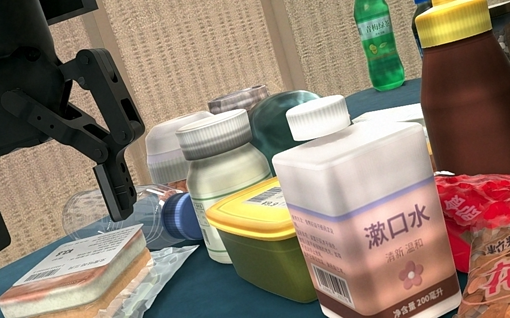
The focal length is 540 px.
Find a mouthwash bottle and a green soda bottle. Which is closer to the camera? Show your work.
Mouthwash bottle: at (354, 176), depth ≈ 22.3 cm
Green soda bottle: at (377, 55), depth ≈ 96.2 cm
Depths: 22.3 < 96.2
Closer to the camera: mouthwash bottle
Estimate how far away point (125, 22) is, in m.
1.383
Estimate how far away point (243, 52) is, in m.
1.574
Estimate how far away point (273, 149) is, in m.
0.410
